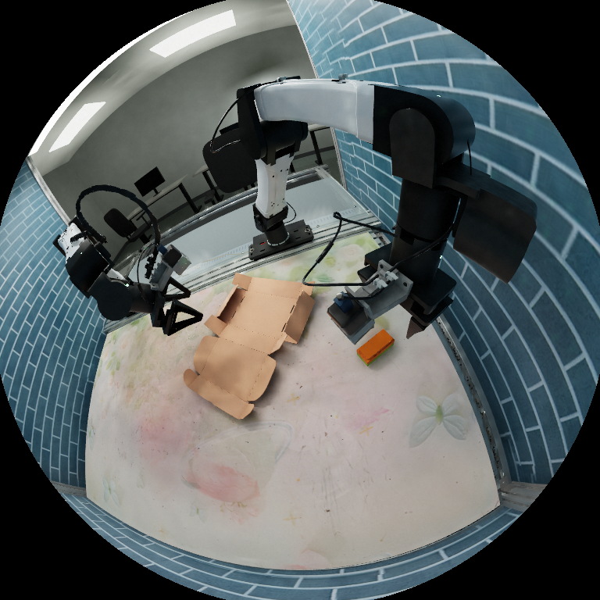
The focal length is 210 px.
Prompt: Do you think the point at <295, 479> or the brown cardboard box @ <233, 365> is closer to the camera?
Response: the point at <295, 479>

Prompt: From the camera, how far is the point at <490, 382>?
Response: 24.6 cm

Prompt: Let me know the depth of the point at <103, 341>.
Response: 67.5 cm

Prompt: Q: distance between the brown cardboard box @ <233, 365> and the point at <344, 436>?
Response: 25.3 cm

